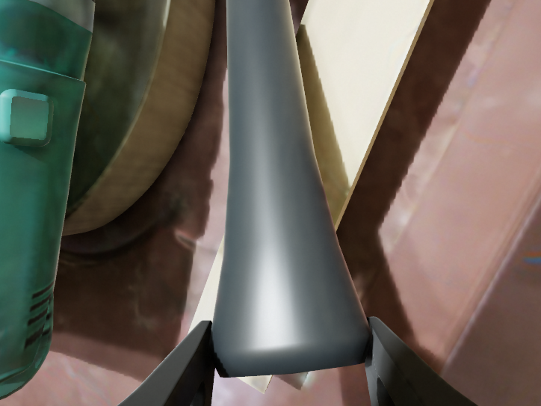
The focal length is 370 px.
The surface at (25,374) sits 169 mm from the camera.
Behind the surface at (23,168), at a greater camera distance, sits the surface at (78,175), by 58 mm.
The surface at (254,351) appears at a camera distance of 85 mm.
